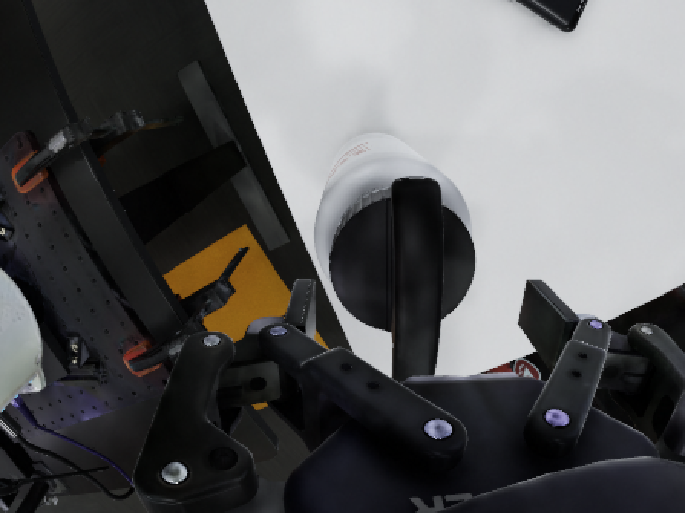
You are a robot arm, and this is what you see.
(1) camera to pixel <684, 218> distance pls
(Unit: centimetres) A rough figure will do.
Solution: 41 cm
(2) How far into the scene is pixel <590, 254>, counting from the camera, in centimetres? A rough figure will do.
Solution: 44 cm
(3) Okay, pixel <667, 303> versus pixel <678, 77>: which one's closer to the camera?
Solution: pixel <678, 77>
